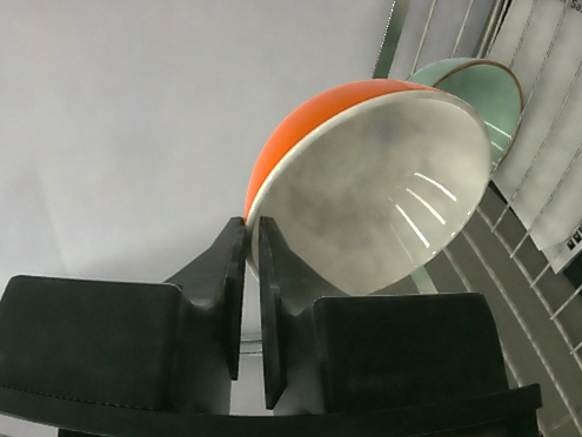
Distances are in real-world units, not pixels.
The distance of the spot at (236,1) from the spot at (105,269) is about 360 mm.
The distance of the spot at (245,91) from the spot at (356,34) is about 110 mm.
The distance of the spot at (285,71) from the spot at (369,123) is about 164 mm.
